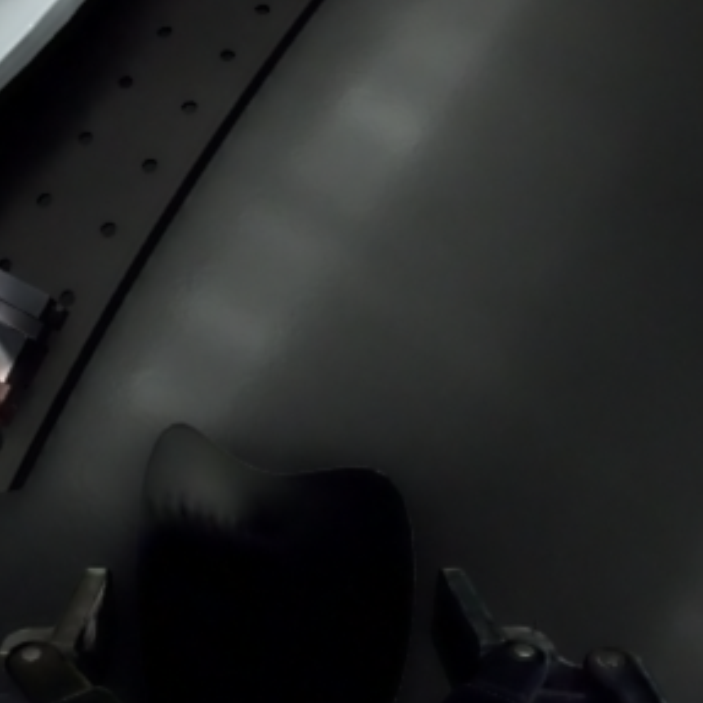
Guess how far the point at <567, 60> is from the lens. ~0.240 metres.
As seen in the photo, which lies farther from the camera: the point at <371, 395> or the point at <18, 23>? The point at <371, 395>.
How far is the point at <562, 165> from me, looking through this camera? ~0.229 metres.
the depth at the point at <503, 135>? ~0.227 metres.
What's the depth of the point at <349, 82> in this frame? ~0.222 metres.
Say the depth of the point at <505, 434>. ~0.207 metres.
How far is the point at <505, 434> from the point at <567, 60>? ~0.157 metres.
